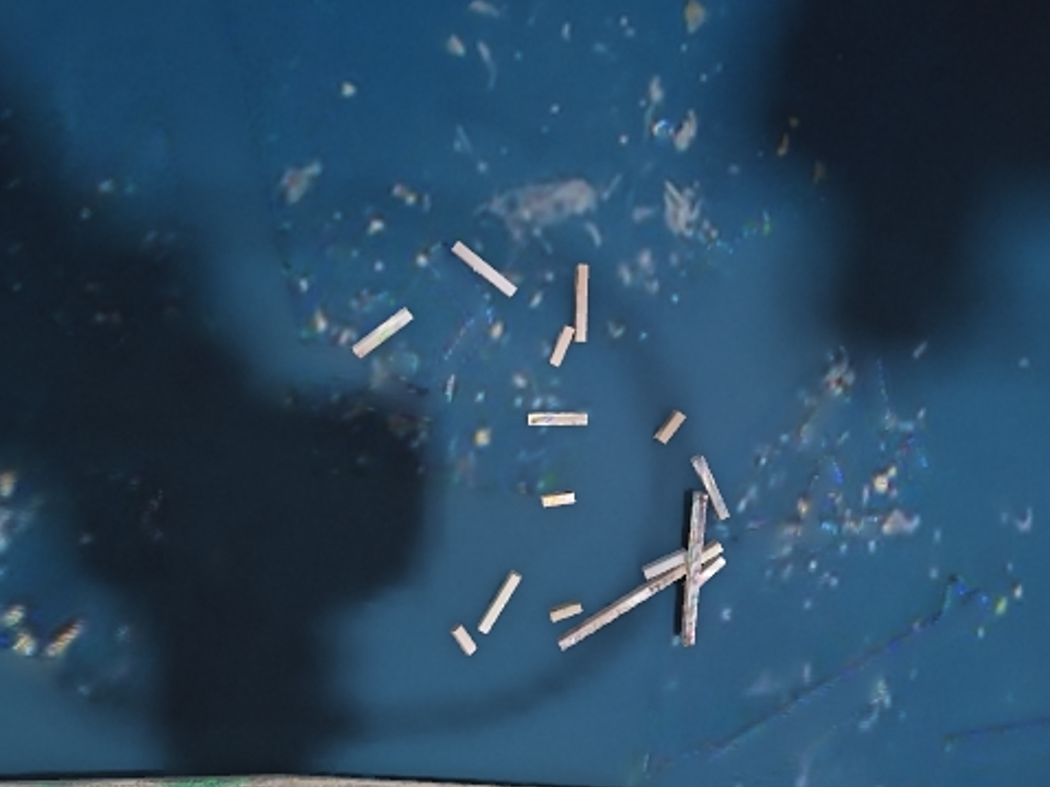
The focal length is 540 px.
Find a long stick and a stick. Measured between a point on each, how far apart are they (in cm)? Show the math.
Long stick: pixel (691, 582), depth ~ 19.3 cm
Stick: pixel (581, 632), depth ~ 19.6 cm
Gap across the image ~ 4.3 cm
Depth gap = 19.6 - 19.3 = 0.3 cm
Straight-line distance = sqrt(gap across the image**2 + depth gap**2) = sqrt(4.3**2 + 0.3**2) = 4.3 cm
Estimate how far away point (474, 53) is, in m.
0.17
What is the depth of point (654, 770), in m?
0.21
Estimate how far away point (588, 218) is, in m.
0.18
